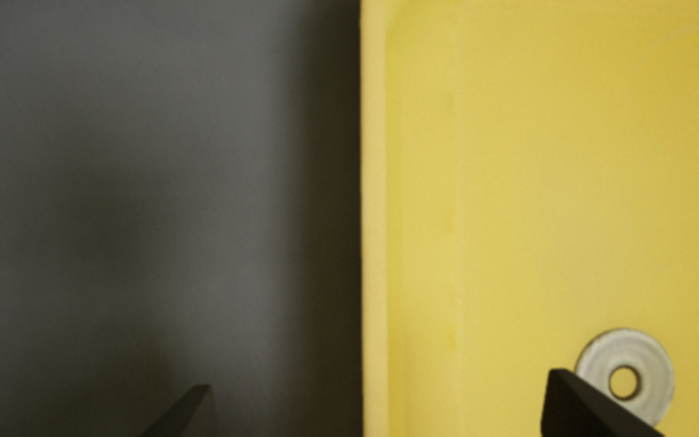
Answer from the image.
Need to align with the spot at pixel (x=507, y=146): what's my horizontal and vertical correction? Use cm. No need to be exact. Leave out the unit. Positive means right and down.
[4, -1]
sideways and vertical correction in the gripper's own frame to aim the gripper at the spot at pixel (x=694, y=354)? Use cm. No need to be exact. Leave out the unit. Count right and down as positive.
[10, 5]
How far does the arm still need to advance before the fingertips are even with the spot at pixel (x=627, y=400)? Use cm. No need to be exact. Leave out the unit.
6
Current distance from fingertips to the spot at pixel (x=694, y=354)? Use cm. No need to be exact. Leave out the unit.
13
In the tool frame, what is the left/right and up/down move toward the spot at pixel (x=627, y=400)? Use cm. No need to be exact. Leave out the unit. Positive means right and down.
[8, 6]
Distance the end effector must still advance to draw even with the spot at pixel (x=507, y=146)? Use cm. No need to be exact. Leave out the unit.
9
